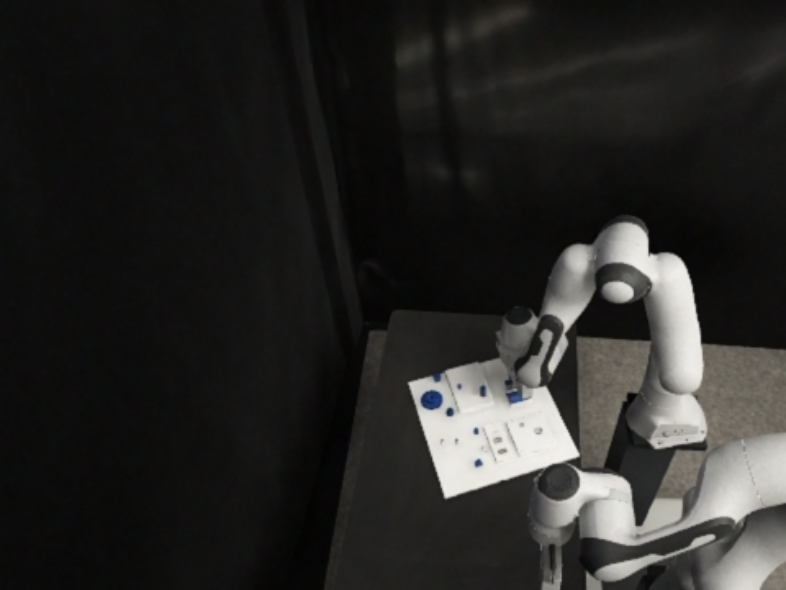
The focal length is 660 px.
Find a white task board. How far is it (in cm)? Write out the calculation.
Pixel: (503, 453)
Edge pixels: (427, 440), (553, 400)
Size in pixels = sqrt((553 - 427)**2 + (440 - 400)**2) = 132 px
Actual size ~ 38.2 cm
Distance from the camera = focal length * actual size / size in pixels = 660 * 38.2 / 132 = 191.0 cm
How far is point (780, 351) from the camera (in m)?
3.056
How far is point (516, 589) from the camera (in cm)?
157.0
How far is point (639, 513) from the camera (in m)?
2.172
